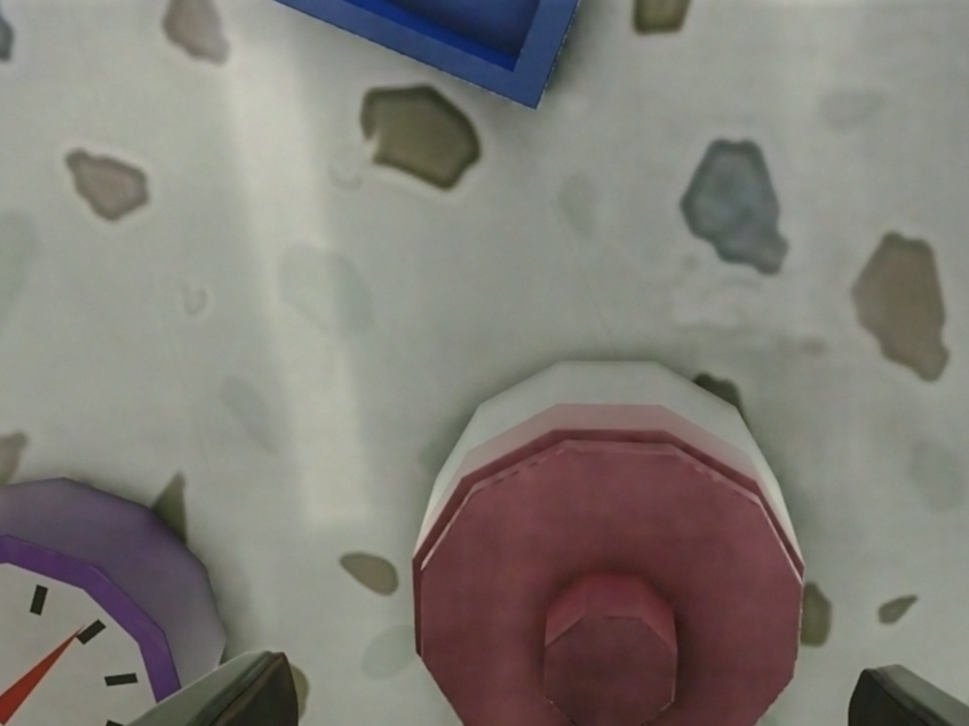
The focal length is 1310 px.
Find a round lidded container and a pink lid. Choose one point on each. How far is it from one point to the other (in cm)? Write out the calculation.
Round lidded container: at (542, 403), depth ≈ 16.6 cm
Pink lid: at (634, 617), depth ≈ 14.7 cm
Offset in the image plane ≈ 2.7 cm
Depth offset = 16.6 - 14.7 = 1.9 cm
Total distance = √(offset in the image plane² + depth offset²) = √(2.7² + 1.9²) = 3.3 cm
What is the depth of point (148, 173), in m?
0.173
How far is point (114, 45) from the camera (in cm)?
16.7
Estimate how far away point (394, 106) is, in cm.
16.9
